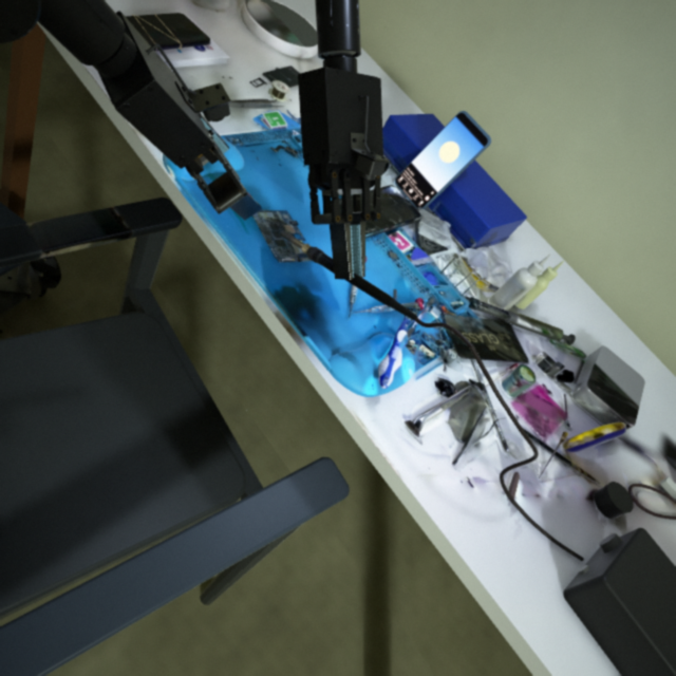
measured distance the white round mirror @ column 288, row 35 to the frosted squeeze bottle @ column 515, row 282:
65.6 centimetres.
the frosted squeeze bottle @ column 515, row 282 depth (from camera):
90.4 centimetres.
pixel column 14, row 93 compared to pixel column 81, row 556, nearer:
Pixel column 81, row 556.
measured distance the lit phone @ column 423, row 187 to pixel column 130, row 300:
54.6 centimetres.
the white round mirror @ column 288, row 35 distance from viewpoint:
114.4 centimetres.
